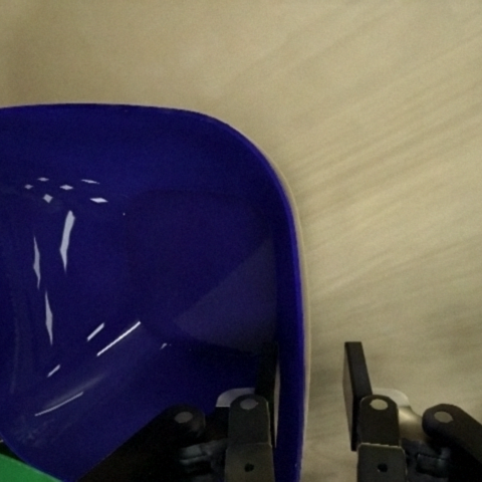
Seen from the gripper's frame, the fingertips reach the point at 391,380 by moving 4.6 cm to the right, 4.8 cm down and 6.0 cm forward.
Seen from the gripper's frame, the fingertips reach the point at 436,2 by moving 5.5 cm to the right, 14.5 cm up and 5.9 cm forward.
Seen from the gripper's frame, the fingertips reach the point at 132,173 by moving 10.2 cm to the left, 6.4 cm up and 9.8 cm forward.
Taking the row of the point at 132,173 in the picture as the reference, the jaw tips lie below it.
